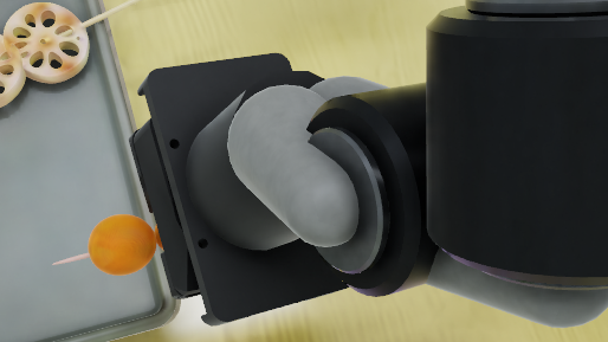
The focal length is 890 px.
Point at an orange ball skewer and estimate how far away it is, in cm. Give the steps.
Location: (109, 250)
Edges: (92, 231), (129, 273)
Span in the image = √((129 − 92)² + (273 − 231)²) = 56 px
Actual span ≈ 2.7 cm
Depth = focal length × actual span ÷ span in the image = 890 × 2.7 ÷ 56 = 42.9 cm
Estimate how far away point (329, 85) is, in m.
0.302
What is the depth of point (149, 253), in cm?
42.2
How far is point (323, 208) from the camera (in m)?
0.238
